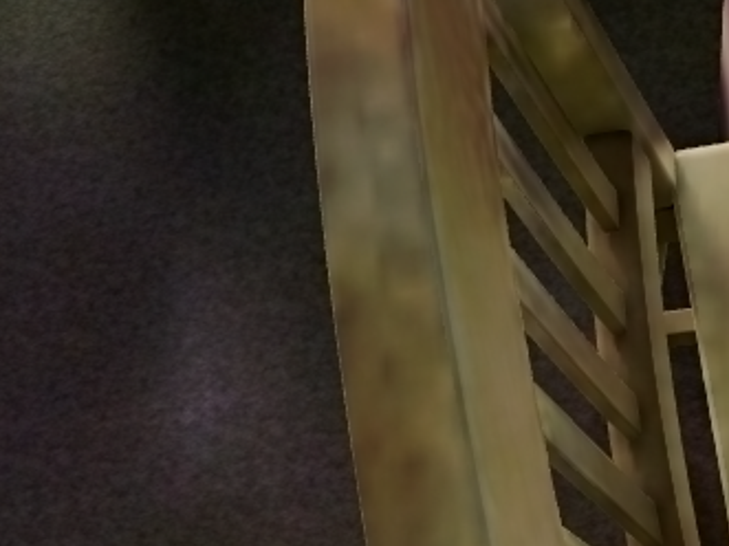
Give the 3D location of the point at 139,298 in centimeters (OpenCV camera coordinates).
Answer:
(-21.3, 2.4, 156.4)

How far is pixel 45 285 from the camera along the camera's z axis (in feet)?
5.206

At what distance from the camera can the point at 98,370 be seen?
1.541 meters

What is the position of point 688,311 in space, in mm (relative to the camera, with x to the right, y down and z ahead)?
(244, 29, 1256)

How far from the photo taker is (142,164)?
1623mm

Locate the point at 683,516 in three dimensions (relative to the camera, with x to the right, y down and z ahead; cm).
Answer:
(16.4, 12.5, 86.2)

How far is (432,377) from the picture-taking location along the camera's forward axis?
0.526 m

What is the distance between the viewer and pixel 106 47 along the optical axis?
1.685 metres

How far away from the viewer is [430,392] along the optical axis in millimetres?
524

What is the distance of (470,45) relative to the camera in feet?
2.151

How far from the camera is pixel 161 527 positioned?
1.470 m

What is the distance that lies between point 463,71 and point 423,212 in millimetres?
106

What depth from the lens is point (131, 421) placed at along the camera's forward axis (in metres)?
1.515
